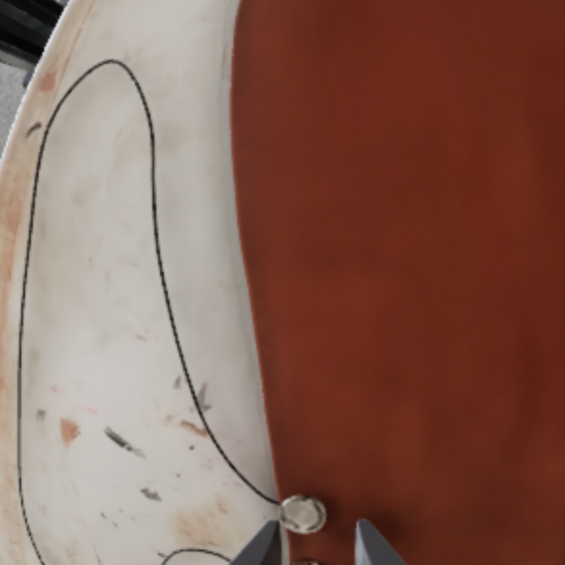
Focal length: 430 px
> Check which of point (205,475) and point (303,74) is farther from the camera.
Point (205,475)
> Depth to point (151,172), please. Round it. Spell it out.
Eleven centimetres
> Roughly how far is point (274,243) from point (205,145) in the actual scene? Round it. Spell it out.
Three centimetres
